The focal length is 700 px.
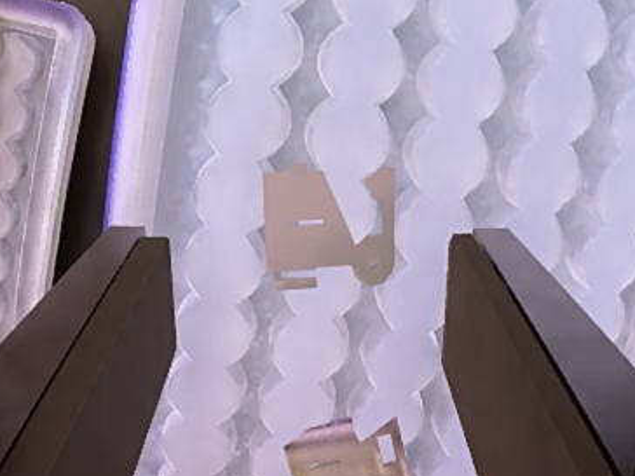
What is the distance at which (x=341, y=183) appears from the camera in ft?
0.337

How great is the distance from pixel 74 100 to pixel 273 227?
0.057 metres

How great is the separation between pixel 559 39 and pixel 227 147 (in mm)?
52

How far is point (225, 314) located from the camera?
4.26 inches

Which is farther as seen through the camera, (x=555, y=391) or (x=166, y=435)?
(x=166, y=435)

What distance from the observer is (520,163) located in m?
0.102

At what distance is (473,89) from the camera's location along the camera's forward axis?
99 millimetres

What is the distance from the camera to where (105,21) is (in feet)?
0.467

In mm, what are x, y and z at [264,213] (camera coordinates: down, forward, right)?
(-4, 102, -8)

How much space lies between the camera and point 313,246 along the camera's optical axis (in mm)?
105

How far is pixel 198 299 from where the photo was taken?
0.353ft

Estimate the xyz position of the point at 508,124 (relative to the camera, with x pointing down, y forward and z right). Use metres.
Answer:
(-0.018, 0.106, 0.030)

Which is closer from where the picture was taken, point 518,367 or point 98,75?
point 518,367

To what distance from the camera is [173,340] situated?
0.253 feet

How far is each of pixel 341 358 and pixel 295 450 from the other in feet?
0.063

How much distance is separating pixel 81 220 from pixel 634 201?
117 millimetres

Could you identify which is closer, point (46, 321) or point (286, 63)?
point (46, 321)
